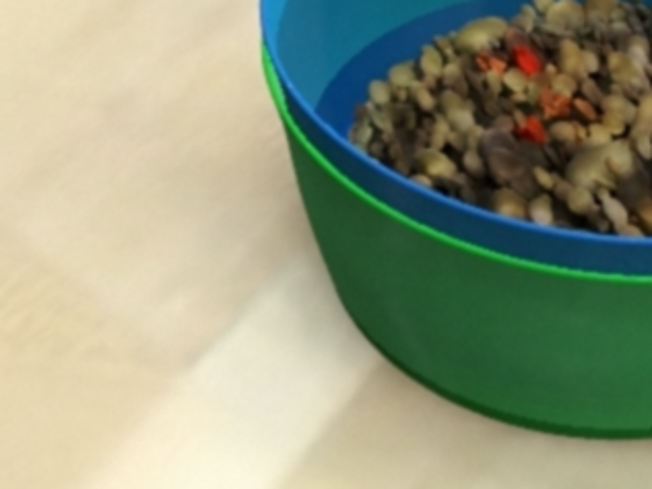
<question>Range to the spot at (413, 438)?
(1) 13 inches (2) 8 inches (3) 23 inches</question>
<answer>1</answer>
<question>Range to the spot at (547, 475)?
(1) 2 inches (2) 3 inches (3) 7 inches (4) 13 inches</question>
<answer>4</answer>
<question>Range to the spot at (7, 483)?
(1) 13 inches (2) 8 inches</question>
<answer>1</answer>
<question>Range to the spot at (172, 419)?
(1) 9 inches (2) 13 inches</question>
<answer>2</answer>
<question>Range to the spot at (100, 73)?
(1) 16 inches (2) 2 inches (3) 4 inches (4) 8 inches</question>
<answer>1</answer>
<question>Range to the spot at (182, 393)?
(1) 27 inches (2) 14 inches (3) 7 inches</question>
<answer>2</answer>
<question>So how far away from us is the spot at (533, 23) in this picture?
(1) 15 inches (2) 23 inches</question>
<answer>1</answer>
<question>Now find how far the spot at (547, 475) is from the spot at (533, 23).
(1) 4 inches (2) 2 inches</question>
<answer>1</answer>
